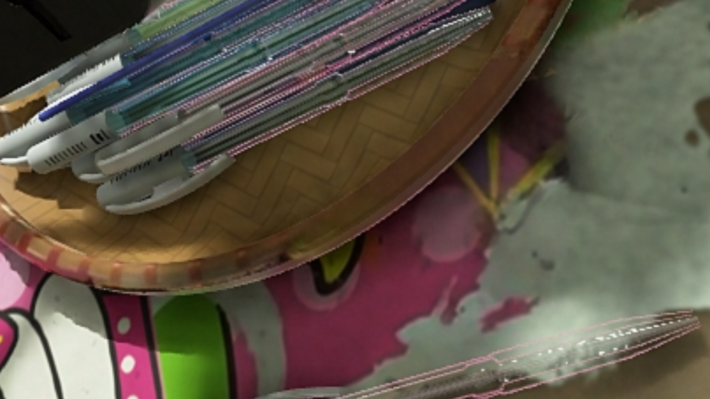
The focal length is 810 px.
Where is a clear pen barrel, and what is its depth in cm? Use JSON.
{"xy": [401, 58], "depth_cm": 24.1}
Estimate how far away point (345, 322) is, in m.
0.232
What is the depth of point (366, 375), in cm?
22.4
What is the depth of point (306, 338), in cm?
23.5
